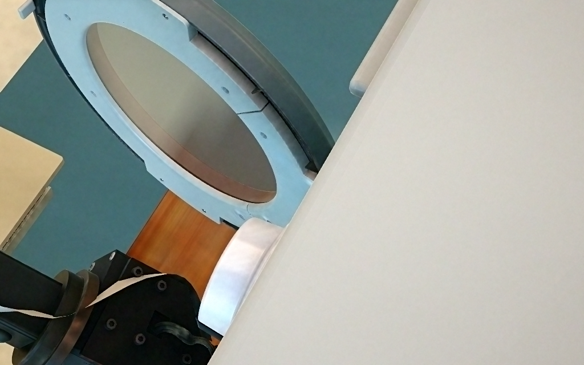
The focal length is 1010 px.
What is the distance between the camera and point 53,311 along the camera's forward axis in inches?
14.91

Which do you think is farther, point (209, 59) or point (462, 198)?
point (209, 59)

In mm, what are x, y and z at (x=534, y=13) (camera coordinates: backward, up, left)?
(-306, 51, -74)

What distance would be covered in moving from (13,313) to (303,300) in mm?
161

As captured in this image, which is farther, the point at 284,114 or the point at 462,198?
the point at 284,114

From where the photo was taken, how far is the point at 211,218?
2.246 ft

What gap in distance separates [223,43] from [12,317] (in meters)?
0.176

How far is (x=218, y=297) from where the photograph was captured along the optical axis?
300 millimetres

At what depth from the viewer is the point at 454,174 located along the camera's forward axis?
0.910ft

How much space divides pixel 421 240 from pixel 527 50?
0.072 metres

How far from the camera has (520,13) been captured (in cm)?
30.6

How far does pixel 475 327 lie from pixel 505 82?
0.253 feet

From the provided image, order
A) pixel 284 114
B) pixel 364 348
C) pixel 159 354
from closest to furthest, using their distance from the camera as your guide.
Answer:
pixel 364 348 < pixel 159 354 < pixel 284 114

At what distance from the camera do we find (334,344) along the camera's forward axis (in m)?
0.252

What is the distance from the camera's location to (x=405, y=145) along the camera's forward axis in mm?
281

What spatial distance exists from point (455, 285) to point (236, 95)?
267mm

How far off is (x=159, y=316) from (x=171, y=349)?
0.014 m

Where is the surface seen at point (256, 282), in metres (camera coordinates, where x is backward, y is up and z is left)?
(-0.261, -0.026, 0.009)

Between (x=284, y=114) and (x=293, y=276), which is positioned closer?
(x=293, y=276)

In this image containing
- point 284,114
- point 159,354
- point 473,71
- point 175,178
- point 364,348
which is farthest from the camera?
point 175,178

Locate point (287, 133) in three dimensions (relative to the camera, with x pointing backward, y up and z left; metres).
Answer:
(-0.514, 0.025, 0.002)

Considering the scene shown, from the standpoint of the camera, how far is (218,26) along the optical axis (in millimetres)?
487

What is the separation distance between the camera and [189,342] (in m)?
0.394
